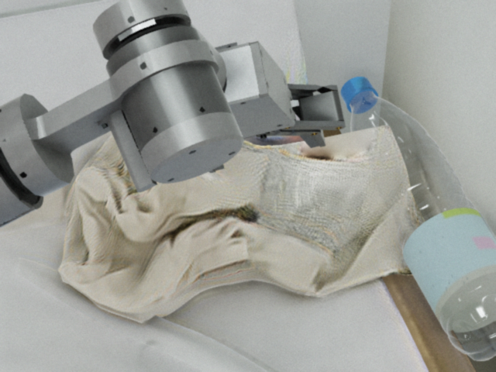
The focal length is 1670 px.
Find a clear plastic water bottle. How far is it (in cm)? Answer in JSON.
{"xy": [397, 153], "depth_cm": 152.6}
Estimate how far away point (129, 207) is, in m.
1.430
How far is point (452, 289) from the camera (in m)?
1.436
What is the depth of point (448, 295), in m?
1.439
